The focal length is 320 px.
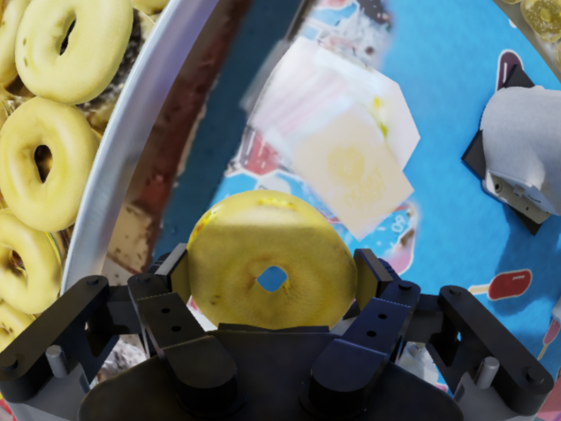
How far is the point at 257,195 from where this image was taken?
12.9 centimetres

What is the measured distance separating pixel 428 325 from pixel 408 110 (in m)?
0.317

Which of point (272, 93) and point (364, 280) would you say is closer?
point (364, 280)

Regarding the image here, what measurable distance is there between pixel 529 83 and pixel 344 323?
434 millimetres

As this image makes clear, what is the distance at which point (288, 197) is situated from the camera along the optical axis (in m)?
0.130

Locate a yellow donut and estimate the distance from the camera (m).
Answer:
(261,243), 0.126 m

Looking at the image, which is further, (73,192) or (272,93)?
(272,93)

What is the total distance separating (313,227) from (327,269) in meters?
0.019

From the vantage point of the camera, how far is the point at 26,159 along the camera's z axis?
14.7 cm

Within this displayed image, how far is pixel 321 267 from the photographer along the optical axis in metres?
0.130

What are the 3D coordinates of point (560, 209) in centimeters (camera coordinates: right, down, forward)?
(37.7, 0.4, 31.1)

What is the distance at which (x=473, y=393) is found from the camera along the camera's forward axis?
0.061m

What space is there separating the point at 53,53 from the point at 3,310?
0.608 feet

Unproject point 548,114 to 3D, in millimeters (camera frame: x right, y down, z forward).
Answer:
(289, -98, 246)

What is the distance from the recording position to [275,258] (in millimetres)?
130

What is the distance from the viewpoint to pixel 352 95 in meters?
0.344

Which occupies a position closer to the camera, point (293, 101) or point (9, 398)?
point (9, 398)

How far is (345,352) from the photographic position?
61 millimetres
